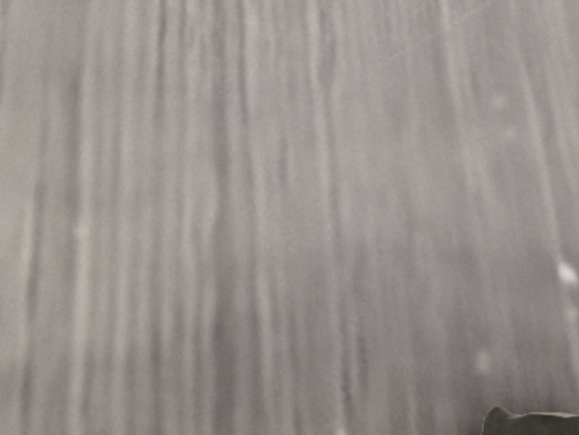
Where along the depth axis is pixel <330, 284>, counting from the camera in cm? around 10.8cm
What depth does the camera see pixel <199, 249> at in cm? around 10.6cm
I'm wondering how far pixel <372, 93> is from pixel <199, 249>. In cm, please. around 4.1cm
